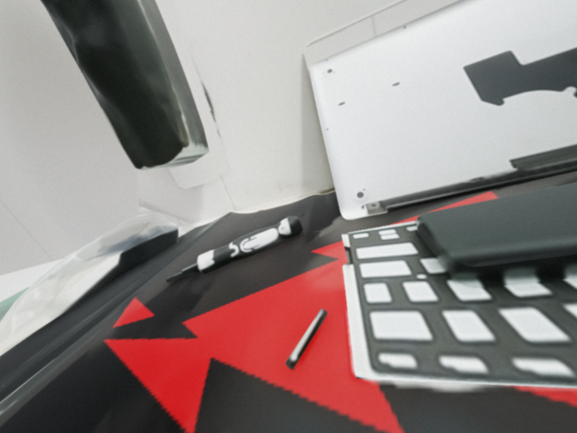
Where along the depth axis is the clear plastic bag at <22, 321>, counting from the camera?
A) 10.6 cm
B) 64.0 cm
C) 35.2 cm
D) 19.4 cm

D

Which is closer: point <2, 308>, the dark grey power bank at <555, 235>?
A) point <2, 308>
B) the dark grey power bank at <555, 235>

B

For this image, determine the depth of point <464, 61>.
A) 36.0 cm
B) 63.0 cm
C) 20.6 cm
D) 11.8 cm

C

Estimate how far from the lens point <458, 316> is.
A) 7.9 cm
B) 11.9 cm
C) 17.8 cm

A

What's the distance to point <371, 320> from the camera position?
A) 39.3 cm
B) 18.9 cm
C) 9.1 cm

C

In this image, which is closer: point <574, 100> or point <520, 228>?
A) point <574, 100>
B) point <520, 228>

B

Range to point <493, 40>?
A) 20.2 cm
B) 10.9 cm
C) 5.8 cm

A

